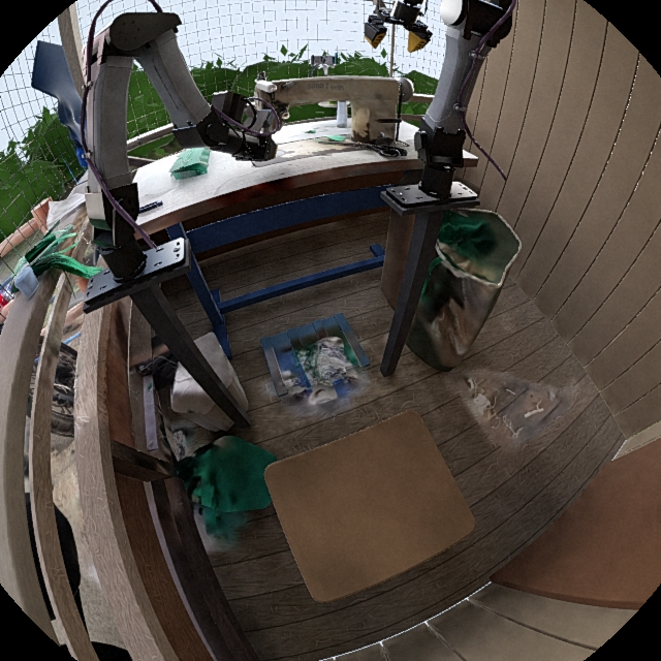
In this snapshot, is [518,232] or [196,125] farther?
[518,232]

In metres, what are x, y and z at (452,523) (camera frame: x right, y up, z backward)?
(0.232, -0.365, -0.424)

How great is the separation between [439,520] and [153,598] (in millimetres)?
636

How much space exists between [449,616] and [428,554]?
0.535 meters

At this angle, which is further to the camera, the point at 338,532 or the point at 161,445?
the point at 161,445

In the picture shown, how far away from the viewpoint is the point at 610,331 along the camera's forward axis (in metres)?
0.876

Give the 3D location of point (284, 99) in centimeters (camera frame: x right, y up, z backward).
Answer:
(-11.7, 59.0, -56.1)

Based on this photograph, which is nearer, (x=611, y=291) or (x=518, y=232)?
(x=611, y=291)

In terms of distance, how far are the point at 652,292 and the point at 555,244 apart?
0.561 meters

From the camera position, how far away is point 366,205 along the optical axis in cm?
108.0

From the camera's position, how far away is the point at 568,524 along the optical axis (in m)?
0.586

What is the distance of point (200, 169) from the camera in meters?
0.635

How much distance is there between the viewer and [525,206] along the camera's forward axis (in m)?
1.162

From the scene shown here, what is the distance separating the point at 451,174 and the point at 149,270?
550 mm

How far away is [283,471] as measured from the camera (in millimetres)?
498

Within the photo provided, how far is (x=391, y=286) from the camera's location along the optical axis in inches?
48.82

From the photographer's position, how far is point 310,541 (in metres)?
0.418
